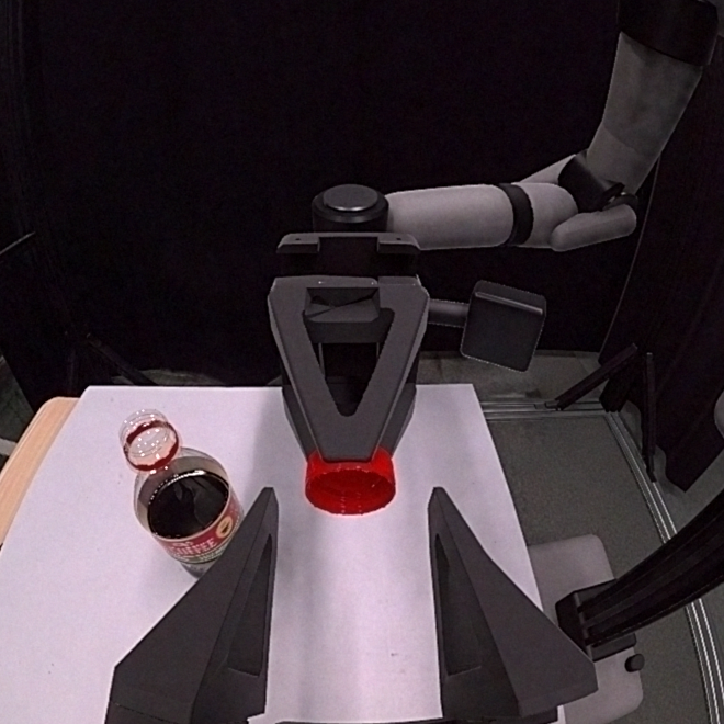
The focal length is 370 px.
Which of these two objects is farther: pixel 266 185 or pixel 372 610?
pixel 266 185

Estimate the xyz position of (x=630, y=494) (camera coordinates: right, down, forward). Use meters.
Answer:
(0.937, 0.455, 0.990)

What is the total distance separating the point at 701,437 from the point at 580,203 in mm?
1091

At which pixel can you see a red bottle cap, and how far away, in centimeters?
(351, 485), 12.8 centimeters

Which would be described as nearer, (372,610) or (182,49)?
(372,610)

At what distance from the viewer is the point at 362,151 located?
1.086 meters

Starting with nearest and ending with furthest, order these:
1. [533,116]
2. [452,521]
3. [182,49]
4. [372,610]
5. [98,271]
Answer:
[452,521], [372,610], [182,49], [533,116], [98,271]

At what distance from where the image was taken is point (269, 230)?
105.1cm

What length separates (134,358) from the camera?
1.314 meters

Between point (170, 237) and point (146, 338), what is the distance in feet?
1.527

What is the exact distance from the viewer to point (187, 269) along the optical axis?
1073 millimetres

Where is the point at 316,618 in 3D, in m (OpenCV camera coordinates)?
(-0.031, 0.183, 0.218)

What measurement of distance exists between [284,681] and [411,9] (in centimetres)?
142.4

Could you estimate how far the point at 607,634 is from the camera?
393 mm

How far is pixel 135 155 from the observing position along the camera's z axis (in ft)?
2.756

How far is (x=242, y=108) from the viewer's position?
0.762m

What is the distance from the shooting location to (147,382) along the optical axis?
124.4 centimetres

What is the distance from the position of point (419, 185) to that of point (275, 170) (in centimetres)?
46.7
